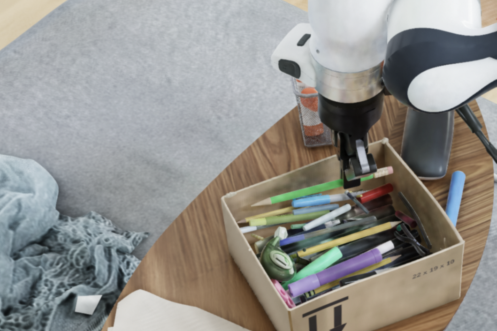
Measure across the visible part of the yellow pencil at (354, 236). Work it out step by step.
True span ≈ 13.5 cm
Opposite edges: (298, 254), (402, 221)
Apparent span = √((402 - 298)² + (254 - 221)²) = 109 px
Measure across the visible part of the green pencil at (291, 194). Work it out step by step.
True span ≈ 11.6 cm
Opposite edges: (251, 205), (342, 182)
Apparent span = √((342 - 251)² + (205 - 182)²) = 94 px
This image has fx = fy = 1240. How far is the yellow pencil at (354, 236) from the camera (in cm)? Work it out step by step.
Depth = focal length × true span / apparent span = 1240 × 13.5 / 109 = 153.6 cm
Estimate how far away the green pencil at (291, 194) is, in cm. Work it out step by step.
Depth = focal length × true span / apparent span = 1240 × 11.6 / 94 = 153.0 cm
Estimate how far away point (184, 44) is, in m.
2.585
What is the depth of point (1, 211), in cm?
221.3
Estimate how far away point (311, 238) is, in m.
1.566
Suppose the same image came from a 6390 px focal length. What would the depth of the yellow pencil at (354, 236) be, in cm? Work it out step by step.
Depth = focal length × true span / apparent span = 6390 × 13.5 / 109 = 791.4 cm
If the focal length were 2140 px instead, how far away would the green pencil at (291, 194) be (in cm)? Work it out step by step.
Depth = focal length × true span / apparent span = 2140 × 11.6 / 94 = 264.1 cm
